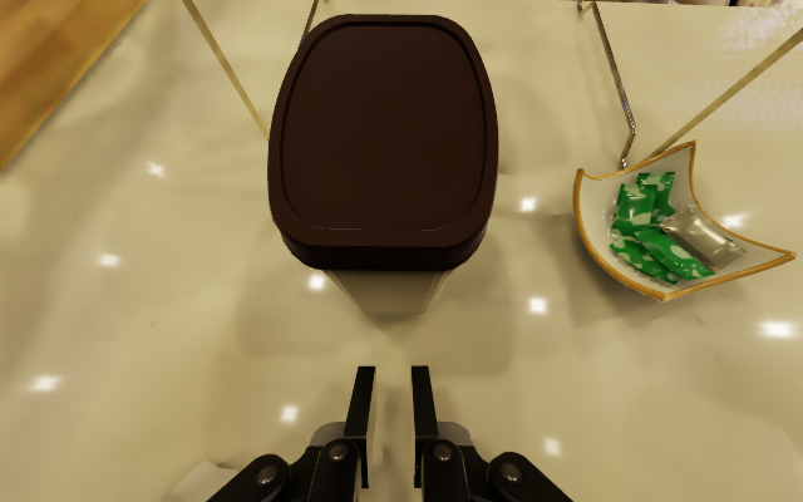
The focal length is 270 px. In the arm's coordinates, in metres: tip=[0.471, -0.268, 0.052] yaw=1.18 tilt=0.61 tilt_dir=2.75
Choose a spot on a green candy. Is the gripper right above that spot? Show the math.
Green candy: pixel (678, 264)
Going straight down, the gripper lands at: (395, 382)
Gap right in the picture ≈ 0.160 m
Gap up in the picture ≈ 0.063 m
Picture right, in the arm's axes = (cos(yaw), sin(yaw)) = (cos(1.18), sin(1.18)) = (0.381, 0.925)
Picture up, in the arm's axes = (-sin(yaw), cos(yaw)) = (-0.925, 0.381)
Move = gap right * picture right + gap up * picture up = 0.160 * (0.381, 0.925) + 0.063 * (-0.925, 0.381) = (0.003, 0.172) m
New position = tip + move = (0.471, -0.268) + (0.003, 0.172) = (0.474, -0.096) m
Length of the move = sqrt(0.003^2 + 0.172^2) = 0.172 m
Lined up (within 0.02 m)? 0.172 >= 0.02, so no
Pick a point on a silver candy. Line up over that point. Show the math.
Silver candy: pixel (681, 225)
Going straight down, the gripper lands at: (395, 382)
Gap right in the picture ≈ 0.173 m
Gap up in the picture ≈ 0.087 m
Picture right, in the arm's axes = (cos(yaw), sin(yaw)) = (cos(1.18), sin(1.18)) = (0.381, 0.925)
Picture up, in the arm's axes = (-sin(yaw), cos(yaw)) = (-0.925, 0.381)
Move = gap right * picture right + gap up * picture up = 0.173 * (0.381, 0.925) + 0.087 * (-0.925, 0.381) = (-0.015, 0.193) m
New position = tip + move = (0.471, -0.268) + (-0.015, 0.193) = (0.456, -0.075) m
Length of the move = sqrt((-0.015)^2 + 0.193^2) = 0.194 m
Lined up to begin with (within 0.02 m)? 0.194 >= 0.02, so no
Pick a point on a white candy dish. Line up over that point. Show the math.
White candy dish: pixel (595, 208)
Going straight down, the gripper lands at: (395, 382)
Gap right in the picture ≈ 0.135 m
Gap up in the picture ≈ 0.108 m
Picture right, in the arm's axes = (cos(yaw), sin(yaw)) = (cos(1.18), sin(1.18)) = (0.381, 0.925)
Picture up, in the arm's axes = (-sin(yaw), cos(yaw)) = (-0.925, 0.381)
Move = gap right * picture right + gap up * picture up = 0.135 * (0.381, 0.925) + 0.108 * (-0.925, 0.381) = (-0.048, 0.166) m
New position = tip + move = (0.471, -0.268) + (-0.048, 0.166) = (0.423, -0.102) m
Length of the move = sqrt((-0.048)^2 + 0.166^2) = 0.173 m
Lined up to begin with (within 0.02 m)? 0.173 >= 0.02, so no
